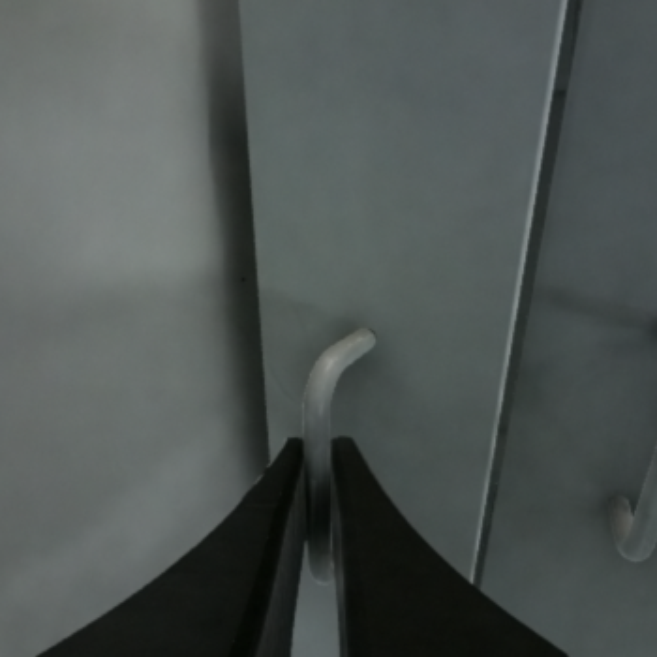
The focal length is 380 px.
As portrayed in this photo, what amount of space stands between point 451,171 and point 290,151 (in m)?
0.042

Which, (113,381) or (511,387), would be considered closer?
(113,381)

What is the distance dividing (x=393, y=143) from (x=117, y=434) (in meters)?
0.105

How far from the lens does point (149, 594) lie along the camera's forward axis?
46 mm

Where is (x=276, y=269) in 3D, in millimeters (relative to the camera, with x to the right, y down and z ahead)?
(-15, -17, 115)

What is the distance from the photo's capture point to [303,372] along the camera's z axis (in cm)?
12.0

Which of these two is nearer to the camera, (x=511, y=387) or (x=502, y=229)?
(x=502, y=229)

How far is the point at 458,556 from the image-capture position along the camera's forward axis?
108 mm

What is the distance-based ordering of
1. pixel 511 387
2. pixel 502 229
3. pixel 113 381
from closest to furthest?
pixel 502 229
pixel 113 381
pixel 511 387

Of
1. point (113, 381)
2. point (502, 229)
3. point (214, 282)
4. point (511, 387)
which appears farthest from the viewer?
point (511, 387)

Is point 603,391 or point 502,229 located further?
point 603,391

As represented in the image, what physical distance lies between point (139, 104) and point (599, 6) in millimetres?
121

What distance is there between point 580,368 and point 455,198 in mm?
79

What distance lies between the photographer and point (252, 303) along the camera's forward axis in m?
0.153

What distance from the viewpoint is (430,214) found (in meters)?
0.090

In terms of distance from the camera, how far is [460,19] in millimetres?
79

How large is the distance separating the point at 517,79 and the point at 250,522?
0.095m

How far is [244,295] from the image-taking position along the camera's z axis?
0.487 ft

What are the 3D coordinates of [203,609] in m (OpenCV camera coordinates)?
(-0.015, 0.033, 0.043)

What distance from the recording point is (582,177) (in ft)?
0.373

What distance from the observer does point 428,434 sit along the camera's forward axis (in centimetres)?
10.3

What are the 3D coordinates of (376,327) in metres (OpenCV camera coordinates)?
(0.013, 0.000, 0.104)

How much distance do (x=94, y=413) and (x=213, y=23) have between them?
0.119 meters
